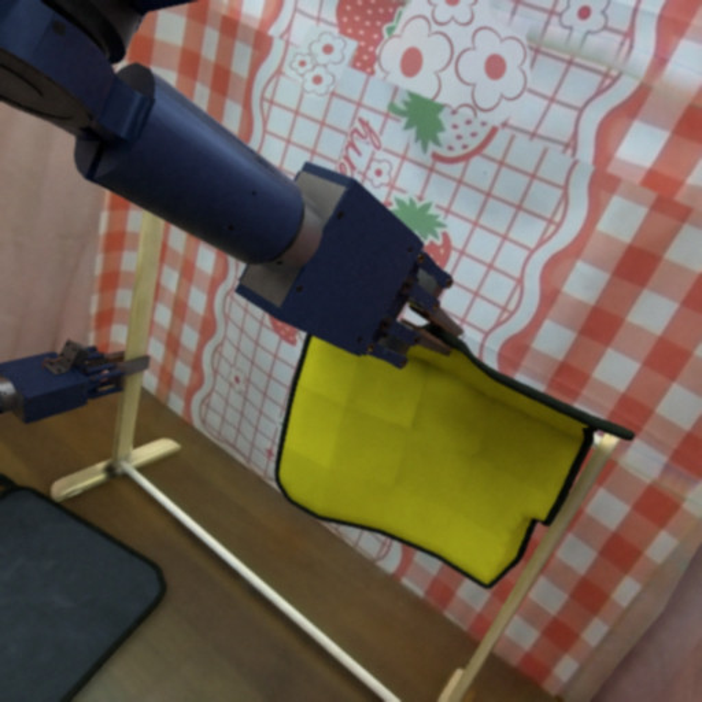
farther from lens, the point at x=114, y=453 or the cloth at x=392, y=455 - The point at x=114, y=453
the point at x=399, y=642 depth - 31.6 inches
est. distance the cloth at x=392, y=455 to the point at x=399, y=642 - 14.6 inches
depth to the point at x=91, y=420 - 40.3 inches
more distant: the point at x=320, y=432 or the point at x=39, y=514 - The point at x=39, y=514
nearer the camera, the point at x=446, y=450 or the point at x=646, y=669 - The point at x=446, y=450
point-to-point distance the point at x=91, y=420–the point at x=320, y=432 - 23.8 inches
